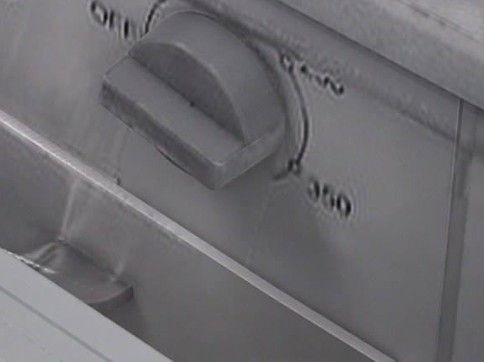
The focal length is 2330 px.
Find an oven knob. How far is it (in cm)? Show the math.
Location: (233, 114)
Edges: (137, 41), (272, 153)
Apparent size = sqrt((272 - 137)^2 + (153 - 41)^2) = 175 px
True size: about 4.1 cm
Depth = focal length * true size / apparent size = 2330 * 4.1 / 175 = 54.6 cm
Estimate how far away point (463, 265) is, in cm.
53.2
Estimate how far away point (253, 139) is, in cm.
54.1
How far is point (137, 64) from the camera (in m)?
0.552
